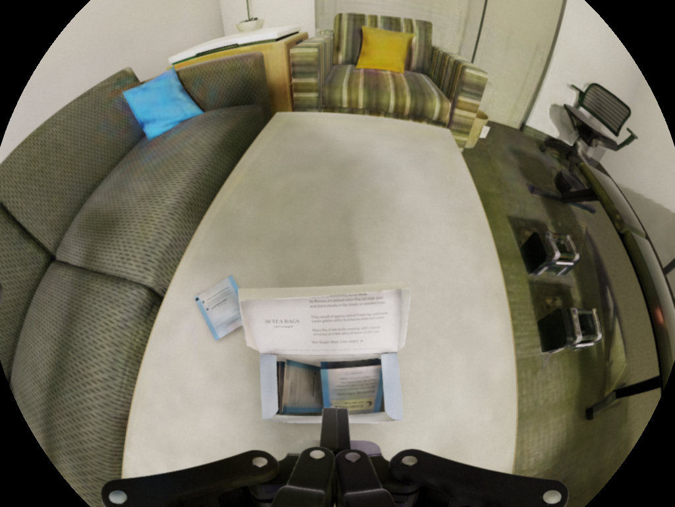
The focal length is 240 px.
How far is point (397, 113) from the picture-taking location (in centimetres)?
96.2

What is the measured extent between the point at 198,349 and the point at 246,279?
127 millimetres

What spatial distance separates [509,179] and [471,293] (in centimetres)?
142.0

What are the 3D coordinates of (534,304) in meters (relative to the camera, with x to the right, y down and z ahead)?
(0.850, 0.220, 0.794)

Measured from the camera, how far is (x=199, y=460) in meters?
0.194

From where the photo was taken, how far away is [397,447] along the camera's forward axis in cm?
21.9

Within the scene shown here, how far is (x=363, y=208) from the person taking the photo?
0.427 m

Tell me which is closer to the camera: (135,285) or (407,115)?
(135,285)

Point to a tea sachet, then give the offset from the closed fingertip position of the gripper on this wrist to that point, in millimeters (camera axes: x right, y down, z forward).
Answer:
(217, 305), offset (-170, -14, 211)

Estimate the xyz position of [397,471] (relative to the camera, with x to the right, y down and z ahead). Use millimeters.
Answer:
(18, 67, 52)

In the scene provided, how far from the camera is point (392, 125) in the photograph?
62.3cm

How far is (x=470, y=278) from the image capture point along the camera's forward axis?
34.8 cm

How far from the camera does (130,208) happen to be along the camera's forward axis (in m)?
0.445

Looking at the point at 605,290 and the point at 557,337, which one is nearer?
the point at 557,337

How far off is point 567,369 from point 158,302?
4.631 ft

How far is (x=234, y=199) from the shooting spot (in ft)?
1.448

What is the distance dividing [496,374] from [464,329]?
0.280ft

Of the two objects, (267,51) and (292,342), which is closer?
(292,342)
